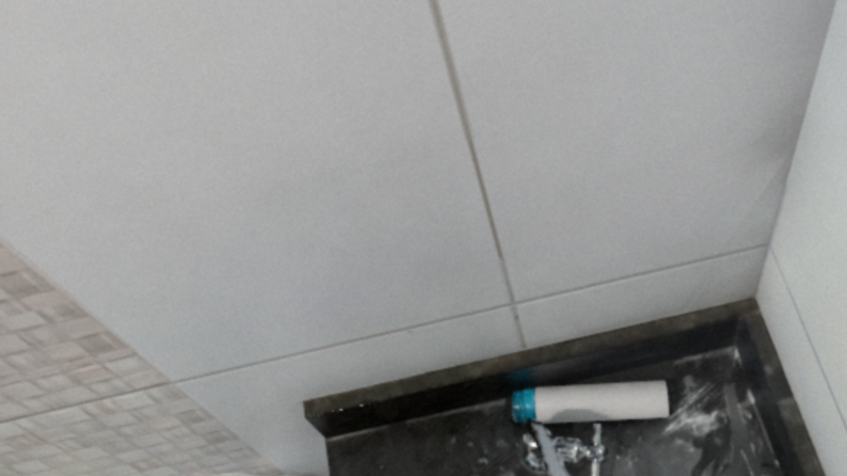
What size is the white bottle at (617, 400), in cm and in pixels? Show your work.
Actual span ≈ 14.1 cm
Endpoints: (535, 405), (667, 398)
Span in pixels = sqrt((667 - 535)^2 + (405 - 398)^2) = 132 px
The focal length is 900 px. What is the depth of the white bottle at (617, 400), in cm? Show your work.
Distance = focal length * actual span / span in pixels = 900 * 14.1 / 132 = 96.1 cm
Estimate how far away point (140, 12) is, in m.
0.495
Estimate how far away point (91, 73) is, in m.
0.526
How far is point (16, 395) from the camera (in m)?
0.855
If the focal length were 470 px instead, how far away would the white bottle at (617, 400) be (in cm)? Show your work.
Distance = focal length * actual span / span in pixels = 470 * 14.1 / 132 = 50.2 cm
